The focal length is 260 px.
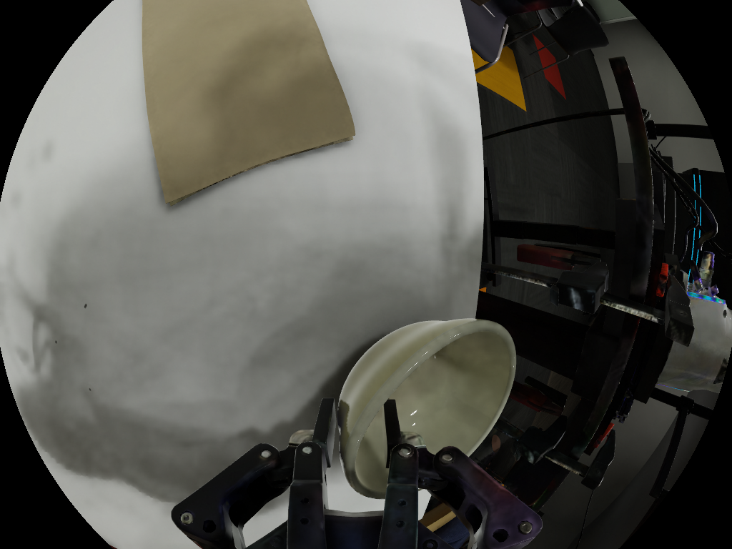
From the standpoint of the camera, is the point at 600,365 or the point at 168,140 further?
the point at 600,365

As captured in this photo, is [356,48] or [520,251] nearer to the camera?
[356,48]

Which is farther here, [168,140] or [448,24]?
[448,24]

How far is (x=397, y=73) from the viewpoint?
5.50 inches

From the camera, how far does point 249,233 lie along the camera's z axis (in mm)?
120

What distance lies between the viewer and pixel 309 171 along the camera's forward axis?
129mm

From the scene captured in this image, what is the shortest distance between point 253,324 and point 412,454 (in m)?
0.103

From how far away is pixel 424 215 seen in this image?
0.552 feet

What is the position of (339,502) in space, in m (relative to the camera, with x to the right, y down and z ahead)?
(-0.027, 0.231, 0.186)

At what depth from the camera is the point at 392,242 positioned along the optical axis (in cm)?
16.0

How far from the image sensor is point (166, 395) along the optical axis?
0.353 feet

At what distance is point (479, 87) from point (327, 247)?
1595mm

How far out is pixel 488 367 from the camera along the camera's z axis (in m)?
0.164

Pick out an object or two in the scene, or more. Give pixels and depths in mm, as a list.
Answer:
- brown paper [275, 91]: 106 mm

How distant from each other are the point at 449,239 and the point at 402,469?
15.2cm

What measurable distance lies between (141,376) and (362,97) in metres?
0.213

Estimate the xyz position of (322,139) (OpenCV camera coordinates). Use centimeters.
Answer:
(-2.3, -7.2, 12.3)

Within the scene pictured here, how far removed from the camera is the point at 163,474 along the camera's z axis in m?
0.106
